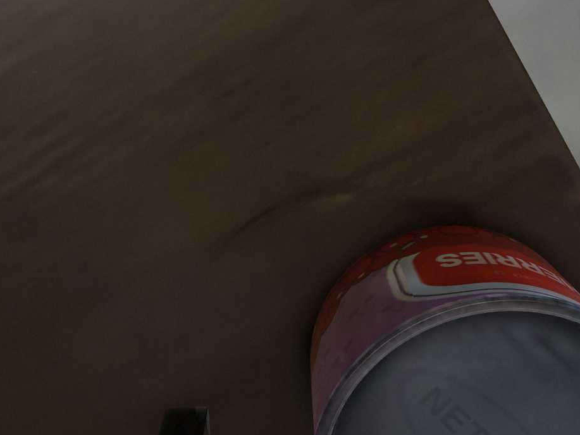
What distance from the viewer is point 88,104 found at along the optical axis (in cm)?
20.3

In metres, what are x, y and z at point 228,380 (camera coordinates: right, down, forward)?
(-0.014, 0.038, 0.219)

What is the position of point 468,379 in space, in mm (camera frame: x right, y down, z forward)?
(32, 29, 169)

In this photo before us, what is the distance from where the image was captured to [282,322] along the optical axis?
0.708 ft

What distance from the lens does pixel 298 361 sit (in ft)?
0.716

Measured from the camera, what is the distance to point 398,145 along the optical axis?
20.6 centimetres

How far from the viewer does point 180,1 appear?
0.651 ft

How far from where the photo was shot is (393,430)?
0.171 metres

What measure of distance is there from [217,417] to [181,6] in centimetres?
9.4

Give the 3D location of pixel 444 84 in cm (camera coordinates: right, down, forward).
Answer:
(3.3, -2.8, 20.3)

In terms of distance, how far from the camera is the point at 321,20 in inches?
7.86

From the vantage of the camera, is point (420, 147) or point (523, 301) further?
point (420, 147)

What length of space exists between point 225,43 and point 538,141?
0.071m

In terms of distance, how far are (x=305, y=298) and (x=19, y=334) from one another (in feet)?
0.216

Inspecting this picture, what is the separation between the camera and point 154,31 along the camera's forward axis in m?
0.200

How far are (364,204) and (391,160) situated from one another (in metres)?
0.011

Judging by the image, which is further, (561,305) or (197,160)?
(197,160)

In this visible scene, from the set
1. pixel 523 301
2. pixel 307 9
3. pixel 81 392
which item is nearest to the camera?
pixel 523 301

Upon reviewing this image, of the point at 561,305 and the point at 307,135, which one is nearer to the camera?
the point at 561,305

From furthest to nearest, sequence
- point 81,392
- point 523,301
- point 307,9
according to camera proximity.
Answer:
1. point 81,392
2. point 307,9
3. point 523,301

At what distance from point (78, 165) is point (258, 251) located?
0.144 ft

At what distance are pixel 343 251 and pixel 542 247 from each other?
0.145 feet

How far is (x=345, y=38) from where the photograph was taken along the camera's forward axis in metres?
0.201
